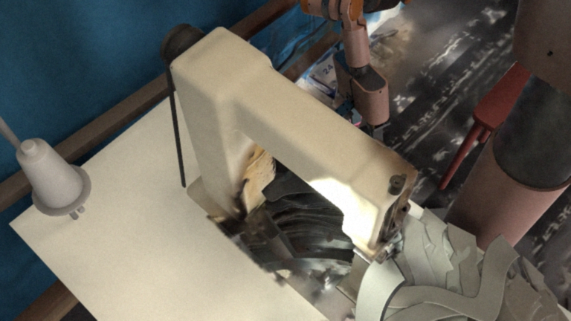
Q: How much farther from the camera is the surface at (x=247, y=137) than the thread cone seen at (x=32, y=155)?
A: The surface at (x=247, y=137) is farther by 14.2 cm.
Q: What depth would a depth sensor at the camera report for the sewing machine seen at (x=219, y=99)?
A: Looks like 75.7 cm.
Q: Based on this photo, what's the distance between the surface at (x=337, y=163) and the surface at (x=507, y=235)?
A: That's roughly 70.1 cm.
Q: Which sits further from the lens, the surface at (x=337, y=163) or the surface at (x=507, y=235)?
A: It's the surface at (x=507, y=235).
